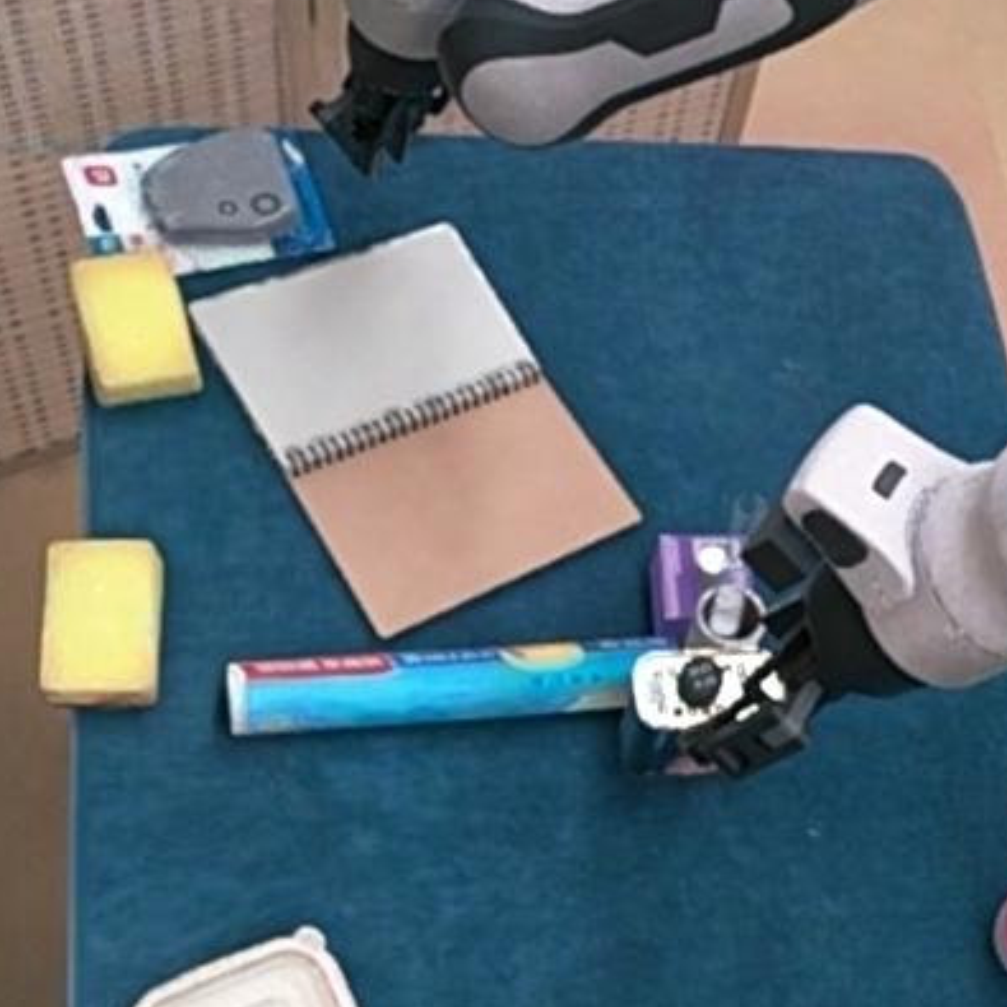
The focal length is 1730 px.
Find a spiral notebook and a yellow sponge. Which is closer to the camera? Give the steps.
Spiral notebook: pixel (401, 358), depth ≈ 128.8 cm
Yellow sponge: pixel (118, 585), depth ≈ 113.7 cm
Comparison: 113.7 < 128.8
Answer: yellow sponge
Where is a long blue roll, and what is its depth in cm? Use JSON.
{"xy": [574, 687], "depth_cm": 116.3}
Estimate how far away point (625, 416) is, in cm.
131.6
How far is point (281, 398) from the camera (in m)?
1.251
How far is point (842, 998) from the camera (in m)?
1.141
